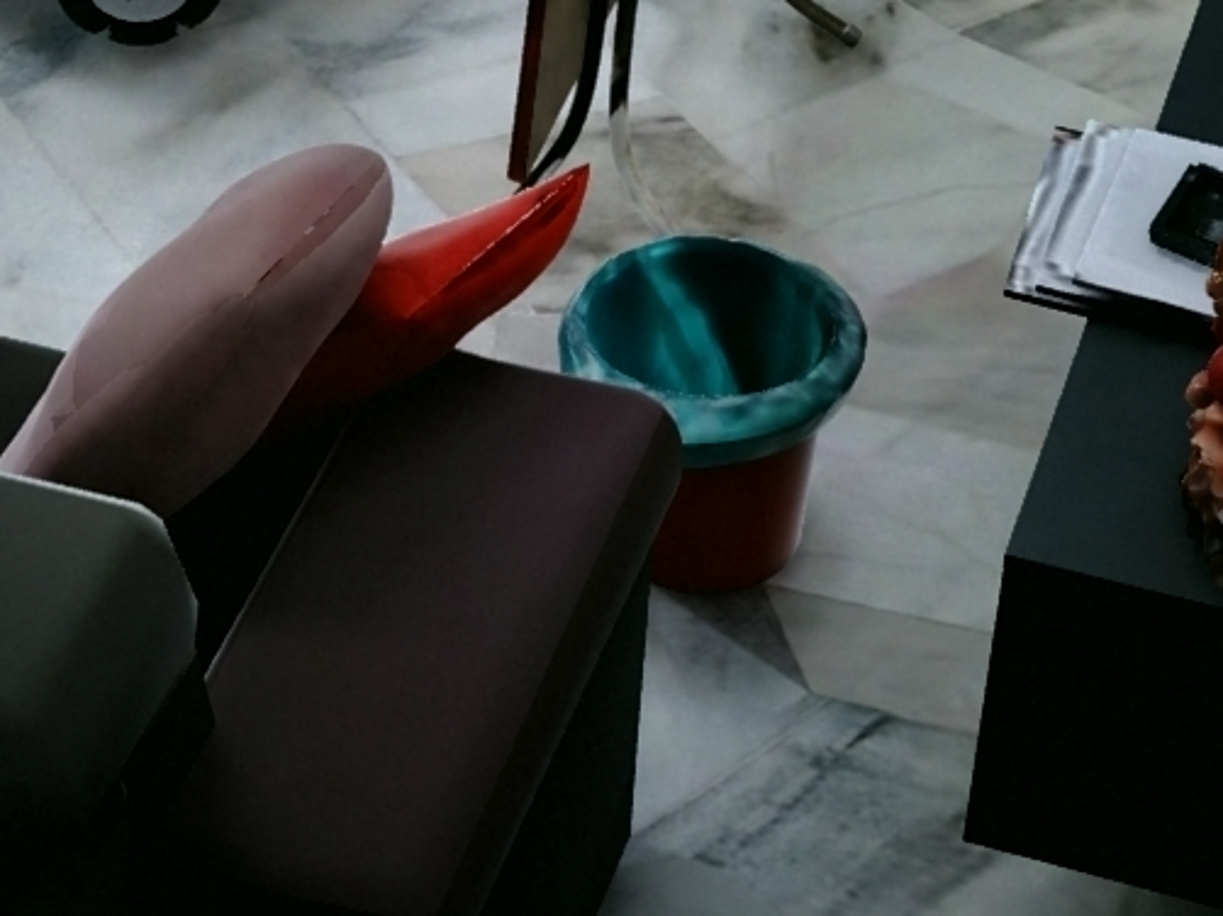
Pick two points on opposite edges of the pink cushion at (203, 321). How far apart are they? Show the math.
Real span ≈ 15.7 cm
Edges: (132, 271), (292, 384)
Span in the image = √((292 - 132)² + (384 - 271)²) = 196 px
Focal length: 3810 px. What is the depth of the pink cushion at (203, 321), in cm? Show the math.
Depth = focal length · real span / span in the image = 3810 · 15.7 / 196 = 305.2 cm
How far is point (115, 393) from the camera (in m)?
2.97
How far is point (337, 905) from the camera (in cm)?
278.1
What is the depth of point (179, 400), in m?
2.96
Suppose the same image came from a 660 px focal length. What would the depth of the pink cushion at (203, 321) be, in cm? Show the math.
Depth = focal length · real span / span in the image = 660 · 15.7 / 196 = 52.9 cm
